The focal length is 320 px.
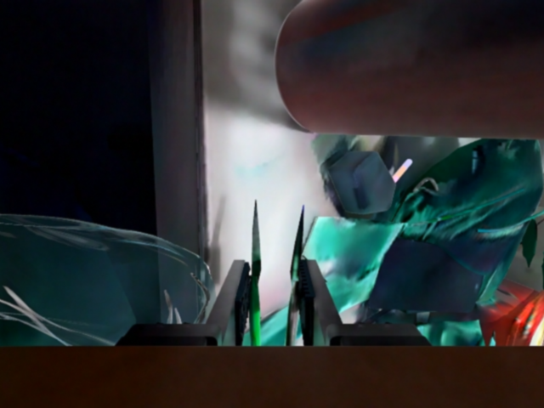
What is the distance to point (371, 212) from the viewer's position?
0.810 feet

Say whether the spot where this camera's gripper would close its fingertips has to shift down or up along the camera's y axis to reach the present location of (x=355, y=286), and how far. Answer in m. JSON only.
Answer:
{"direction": "down", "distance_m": 0.030}

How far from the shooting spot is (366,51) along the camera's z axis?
0.448 ft

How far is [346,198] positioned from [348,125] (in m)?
0.079

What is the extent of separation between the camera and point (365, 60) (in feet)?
0.454

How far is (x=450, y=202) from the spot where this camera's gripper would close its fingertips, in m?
0.219

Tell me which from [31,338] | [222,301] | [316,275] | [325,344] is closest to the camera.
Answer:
[325,344]

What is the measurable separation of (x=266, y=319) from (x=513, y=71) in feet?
0.614

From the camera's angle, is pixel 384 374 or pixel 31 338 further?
pixel 31 338

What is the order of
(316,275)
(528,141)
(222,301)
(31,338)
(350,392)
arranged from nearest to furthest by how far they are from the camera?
1. (350,392)
2. (222,301)
3. (316,275)
4. (31,338)
5. (528,141)

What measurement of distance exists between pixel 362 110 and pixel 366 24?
38mm

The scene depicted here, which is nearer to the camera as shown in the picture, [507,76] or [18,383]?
[18,383]

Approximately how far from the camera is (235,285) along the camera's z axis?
0.133 m

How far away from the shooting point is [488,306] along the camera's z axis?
1.270 feet

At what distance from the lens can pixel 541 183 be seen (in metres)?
0.298

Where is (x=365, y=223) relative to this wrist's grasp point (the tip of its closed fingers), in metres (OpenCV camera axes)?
(0.076, -0.024, 0.098)

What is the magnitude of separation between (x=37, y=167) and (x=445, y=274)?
406 mm

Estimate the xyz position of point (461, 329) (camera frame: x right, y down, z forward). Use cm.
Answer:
(20.4, 13.4, 33.6)

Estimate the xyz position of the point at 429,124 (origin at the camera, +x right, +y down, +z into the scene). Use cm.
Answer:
(7.0, -3.5, 13.9)

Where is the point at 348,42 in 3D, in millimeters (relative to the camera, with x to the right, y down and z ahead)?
(35, -73, 142)

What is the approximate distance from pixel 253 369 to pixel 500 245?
0.360 metres

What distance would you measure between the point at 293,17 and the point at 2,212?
10.23 inches

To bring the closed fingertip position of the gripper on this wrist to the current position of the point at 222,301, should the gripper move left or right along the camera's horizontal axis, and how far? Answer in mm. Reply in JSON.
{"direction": "left", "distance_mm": 20}

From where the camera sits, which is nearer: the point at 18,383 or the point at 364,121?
the point at 18,383

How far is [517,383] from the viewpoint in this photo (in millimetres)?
64

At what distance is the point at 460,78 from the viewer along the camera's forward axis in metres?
0.114

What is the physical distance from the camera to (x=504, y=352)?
0.074m
